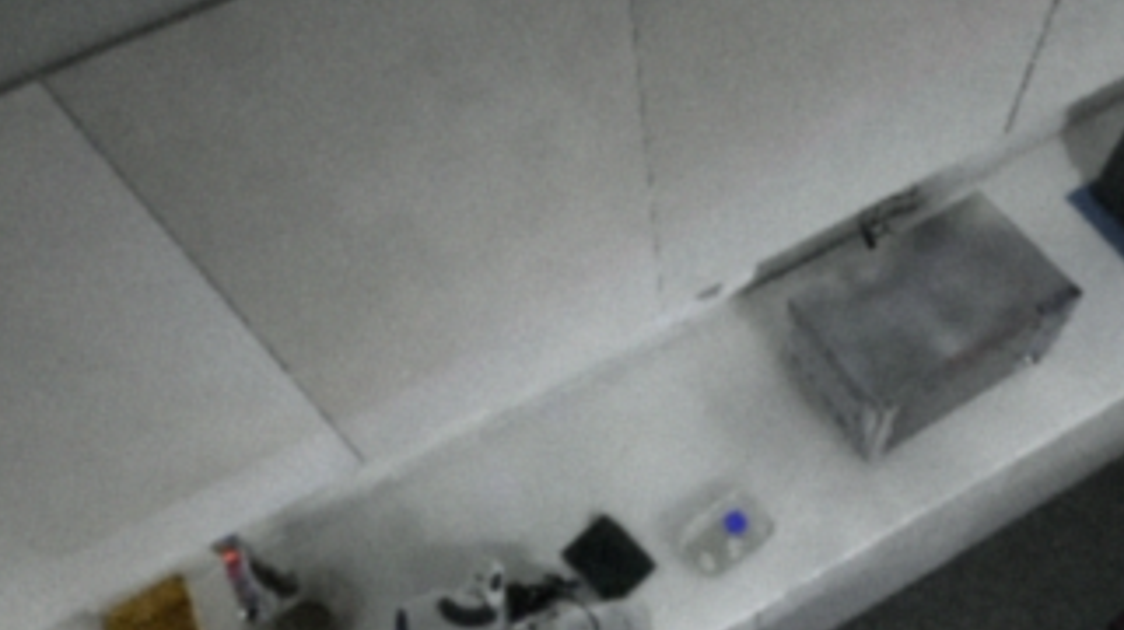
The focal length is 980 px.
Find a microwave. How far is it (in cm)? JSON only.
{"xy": [898, 376], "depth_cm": 170.7}
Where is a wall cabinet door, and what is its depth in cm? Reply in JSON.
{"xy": [404, 159], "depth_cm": 89.7}
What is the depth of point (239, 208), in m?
0.845
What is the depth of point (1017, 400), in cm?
194.0
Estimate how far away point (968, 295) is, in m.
1.778
